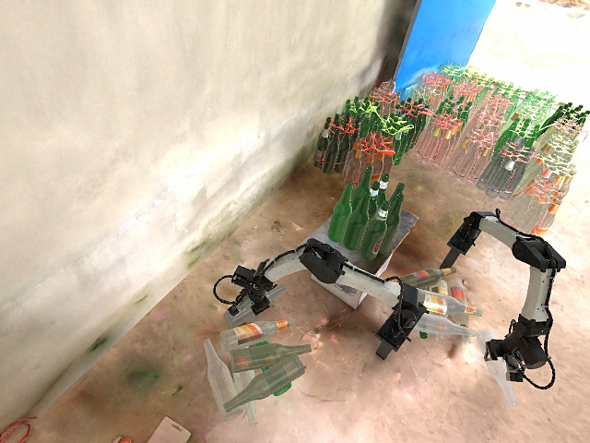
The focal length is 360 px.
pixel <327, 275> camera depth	3.5 feet
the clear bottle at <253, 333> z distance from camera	4.1 feet
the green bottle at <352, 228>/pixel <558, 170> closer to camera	the green bottle at <352, 228>
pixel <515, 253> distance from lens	3.9 feet
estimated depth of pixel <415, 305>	3.5 feet
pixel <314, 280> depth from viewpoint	5.2 feet
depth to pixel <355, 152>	6.2 feet
